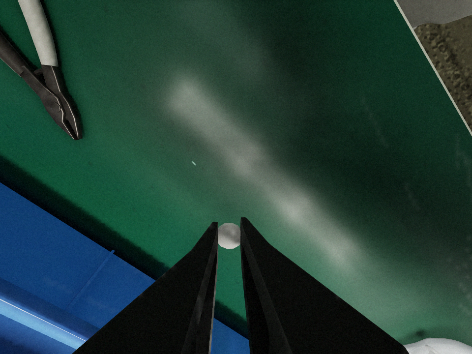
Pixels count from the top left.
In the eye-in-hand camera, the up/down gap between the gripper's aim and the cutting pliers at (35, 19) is 109 millimetres up.
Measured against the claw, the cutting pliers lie left.
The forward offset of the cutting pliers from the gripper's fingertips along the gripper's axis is 64 millimetres.
